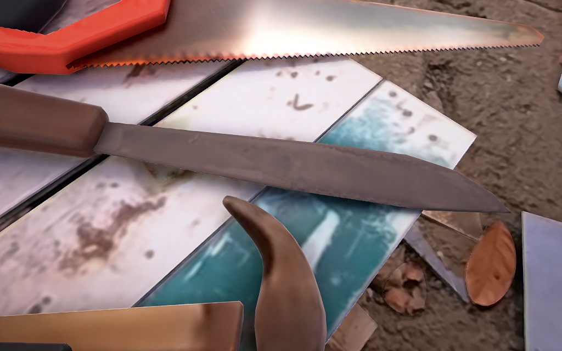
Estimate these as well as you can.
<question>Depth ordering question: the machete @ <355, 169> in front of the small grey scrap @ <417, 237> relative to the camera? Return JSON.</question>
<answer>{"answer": true}</answer>
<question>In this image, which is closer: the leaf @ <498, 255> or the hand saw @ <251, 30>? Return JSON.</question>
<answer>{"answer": "hand saw"}</answer>
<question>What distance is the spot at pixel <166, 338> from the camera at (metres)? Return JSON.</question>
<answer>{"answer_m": 0.160}</answer>
